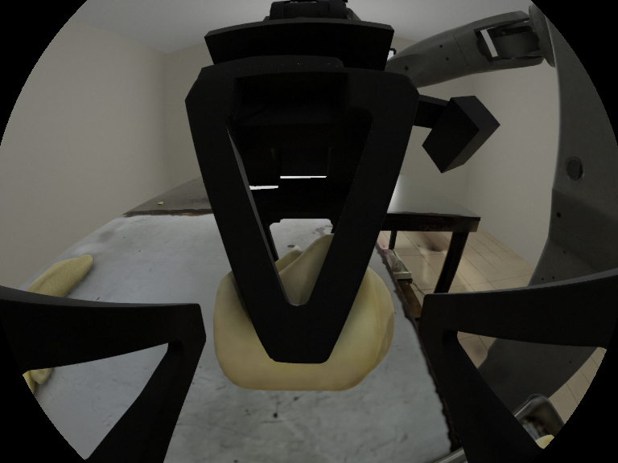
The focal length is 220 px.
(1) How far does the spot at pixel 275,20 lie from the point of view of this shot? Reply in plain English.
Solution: The spot at pixel 275,20 appears at a camera distance of 5.0 cm.
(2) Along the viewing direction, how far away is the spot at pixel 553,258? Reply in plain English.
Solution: In camera coordinates, the spot at pixel 553,258 has a depth of 18.5 cm.
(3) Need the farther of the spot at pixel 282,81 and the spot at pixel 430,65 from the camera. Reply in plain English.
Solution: Checking the spot at pixel 282,81 against the spot at pixel 430,65, the farther from the camera turns out to be the spot at pixel 430,65.
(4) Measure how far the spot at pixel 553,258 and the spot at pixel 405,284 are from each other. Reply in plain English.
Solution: distance from the spot at pixel 553,258 to the spot at pixel 405,284 is roughly 126.4 cm
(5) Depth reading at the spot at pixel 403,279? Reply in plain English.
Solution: The distance between the lens and the spot at pixel 403,279 is 141.7 cm.
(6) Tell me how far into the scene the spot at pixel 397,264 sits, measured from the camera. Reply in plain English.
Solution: The camera is separated from the spot at pixel 397,264 by 153.3 cm.
